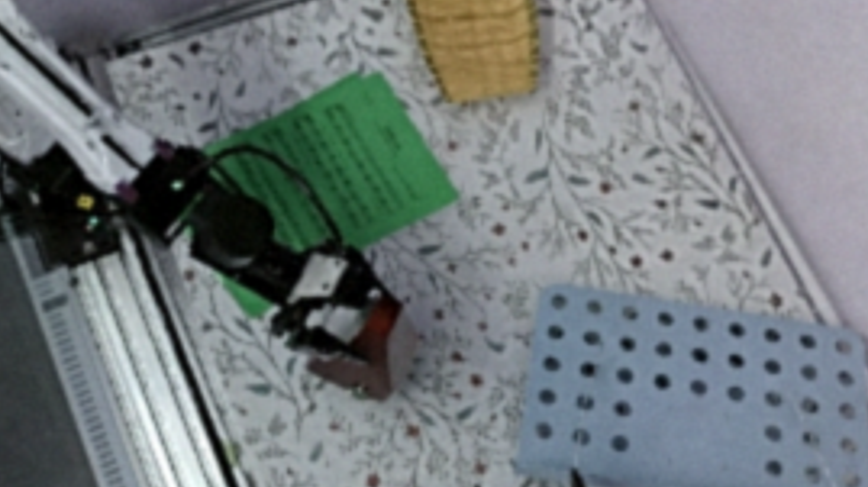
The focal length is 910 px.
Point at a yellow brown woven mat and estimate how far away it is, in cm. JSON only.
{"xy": [469, 53], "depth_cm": 118.5}
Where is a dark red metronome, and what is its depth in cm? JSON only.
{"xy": [375, 378], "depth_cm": 97.4}
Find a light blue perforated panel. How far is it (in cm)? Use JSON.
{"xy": [730, 462], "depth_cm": 100.9}
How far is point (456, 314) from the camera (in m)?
1.092
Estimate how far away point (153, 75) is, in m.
1.150
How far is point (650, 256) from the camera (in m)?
1.134
